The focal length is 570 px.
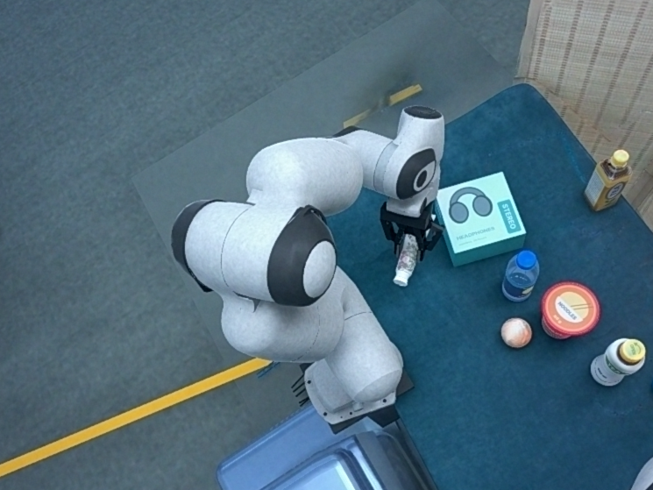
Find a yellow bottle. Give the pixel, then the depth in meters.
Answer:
[606,186], 1.214 meters

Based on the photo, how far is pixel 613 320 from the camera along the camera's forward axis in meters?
1.232

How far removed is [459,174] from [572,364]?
0.524 metres

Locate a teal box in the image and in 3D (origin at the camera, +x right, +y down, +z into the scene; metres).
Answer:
(481,229), at (0.348, -0.035, 1.277)

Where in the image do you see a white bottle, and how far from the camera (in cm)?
[604, 365], 110.8 cm

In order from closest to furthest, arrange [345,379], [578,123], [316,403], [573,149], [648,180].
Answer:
[345,379] → [316,403] → [573,149] → [578,123] → [648,180]

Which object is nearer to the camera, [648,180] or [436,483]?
[436,483]

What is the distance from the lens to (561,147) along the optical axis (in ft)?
4.627

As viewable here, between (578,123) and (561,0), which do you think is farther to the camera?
(578,123)

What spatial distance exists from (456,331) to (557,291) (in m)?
0.246

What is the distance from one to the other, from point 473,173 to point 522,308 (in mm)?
364

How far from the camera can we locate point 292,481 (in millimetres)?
1219

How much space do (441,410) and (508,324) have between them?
0.236 meters

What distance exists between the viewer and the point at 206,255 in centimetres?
68.2

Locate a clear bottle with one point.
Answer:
[518, 289]

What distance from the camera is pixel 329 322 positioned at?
813mm

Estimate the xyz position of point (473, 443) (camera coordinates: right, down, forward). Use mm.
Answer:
(311, 418, 1197)

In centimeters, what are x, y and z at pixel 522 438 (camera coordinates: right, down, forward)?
(41.0, 40.4, 118.1)

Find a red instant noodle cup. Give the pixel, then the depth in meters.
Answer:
[570, 319], 1.128 meters

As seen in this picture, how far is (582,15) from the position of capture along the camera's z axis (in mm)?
1318

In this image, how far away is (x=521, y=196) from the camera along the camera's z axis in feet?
4.537

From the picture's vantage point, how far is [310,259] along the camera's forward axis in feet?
2.093
